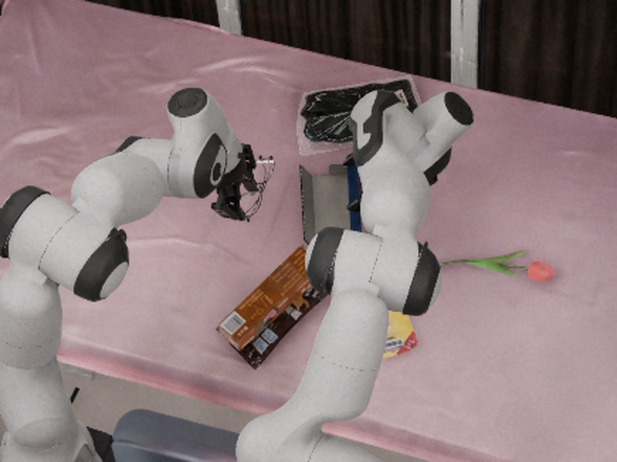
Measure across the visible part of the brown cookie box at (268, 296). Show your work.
Physical size ≈ 6.5 cm
Opposite edges: (258, 286), (282, 311)
Apparent size = √((282 - 258)² + (311 - 286)²) = 35 px
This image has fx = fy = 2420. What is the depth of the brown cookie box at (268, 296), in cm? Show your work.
Distance = focal length × physical size / apparent size = 2420 × 6.5 / 35 = 449.4 cm
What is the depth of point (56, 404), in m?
3.872
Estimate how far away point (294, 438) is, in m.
3.794
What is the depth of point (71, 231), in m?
3.662
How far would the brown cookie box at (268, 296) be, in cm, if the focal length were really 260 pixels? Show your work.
Distance = focal length × physical size / apparent size = 260 × 6.5 / 35 = 48.3 cm
